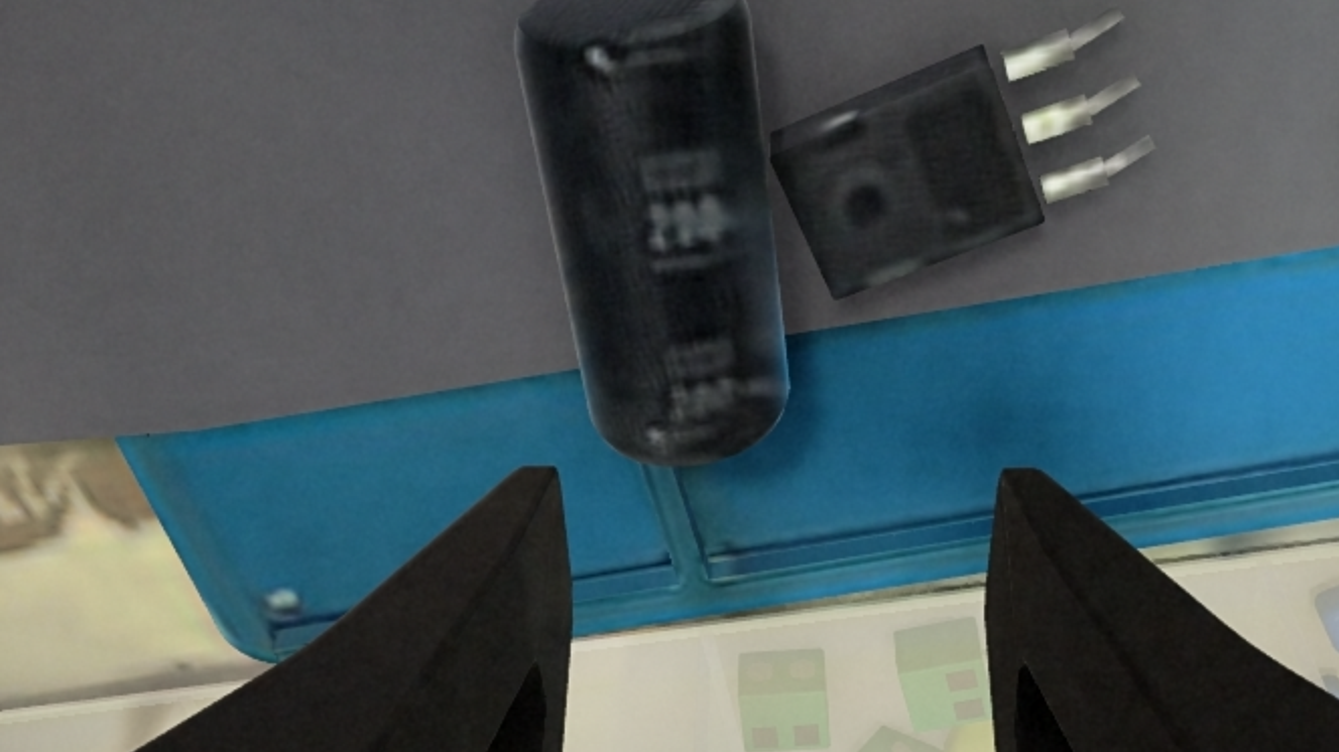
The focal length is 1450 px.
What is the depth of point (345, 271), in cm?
14.2
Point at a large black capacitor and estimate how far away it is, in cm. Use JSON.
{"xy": [632, 214], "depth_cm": 11.6}
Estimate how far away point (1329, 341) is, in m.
0.151
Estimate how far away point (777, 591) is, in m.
0.168
